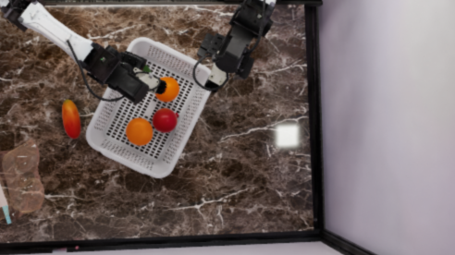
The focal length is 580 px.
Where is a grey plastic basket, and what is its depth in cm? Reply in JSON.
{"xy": [165, 169], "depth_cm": 164.7}
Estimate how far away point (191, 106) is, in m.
1.707
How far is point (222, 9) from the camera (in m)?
1.780
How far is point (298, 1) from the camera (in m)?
1.802
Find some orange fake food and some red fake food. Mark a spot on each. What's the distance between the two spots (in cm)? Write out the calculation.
Orange fake food: pixel (141, 132), depth ≈ 166.7 cm
Red fake food: pixel (163, 123), depth ≈ 166.4 cm
Gap in the image plane ≈ 6.7 cm
Depth gap = 166.7 − 166.4 = 0.3 cm
Straight-line distance = √(gap in the image plane² + depth gap²) = √(6.7² + 0.3²) = 6.7 cm
